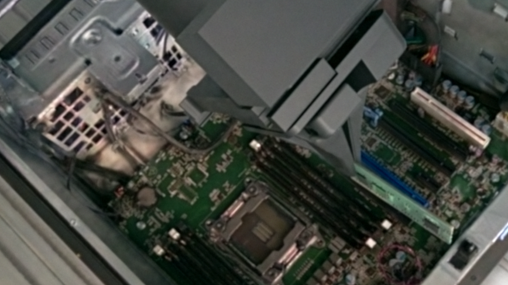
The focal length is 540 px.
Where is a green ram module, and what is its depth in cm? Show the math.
Location: (426, 218)
Edges: (355, 170), (451, 235)
Span in the image = √((451 − 355)² + (235 − 170)²) = 116 px
Real span ≈ 6.5 cm
Distance = focal length × real span ÷ span in the image = 540 × 6.5 ÷ 116 = 30.3 cm
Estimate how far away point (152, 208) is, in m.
0.53
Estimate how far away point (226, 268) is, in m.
0.50
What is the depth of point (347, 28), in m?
0.20
